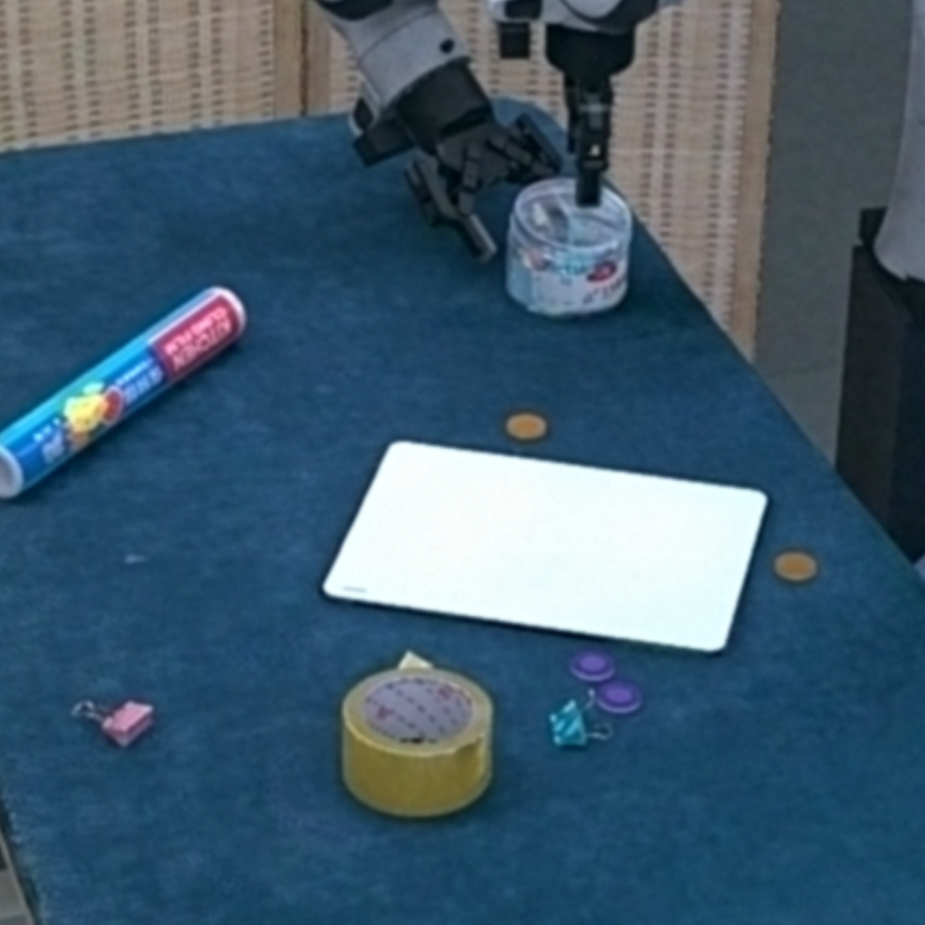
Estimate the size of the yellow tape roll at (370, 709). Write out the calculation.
Real span ≈ 9.9 cm
Edges: (343, 741), (491, 741)
Span in the image = 491 - 343 = 148 px
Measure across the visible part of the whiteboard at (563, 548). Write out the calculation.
Real span ≈ 30.5 cm
Edges: (351, 517), (750, 576)
Span in the image = √((750 - 351)² + (576 - 517)²) = 403 px
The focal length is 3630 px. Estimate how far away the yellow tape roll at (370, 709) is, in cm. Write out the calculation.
Distance from the camera = focal length · real span / span in the image = 3630 · 9.9 / 148 = 242.8 cm
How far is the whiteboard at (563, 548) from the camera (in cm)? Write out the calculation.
Distance from the camera = focal length · real span / span in the image = 3630 · 30.5 / 403 = 274.7 cm
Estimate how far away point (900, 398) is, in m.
3.105
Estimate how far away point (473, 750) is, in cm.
242.4
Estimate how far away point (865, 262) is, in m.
3.165
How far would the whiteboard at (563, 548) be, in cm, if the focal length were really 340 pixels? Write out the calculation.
Distance from the camera = focal length · real span / span in the image = 340 · 30.5 / 403 = 25.7 cm
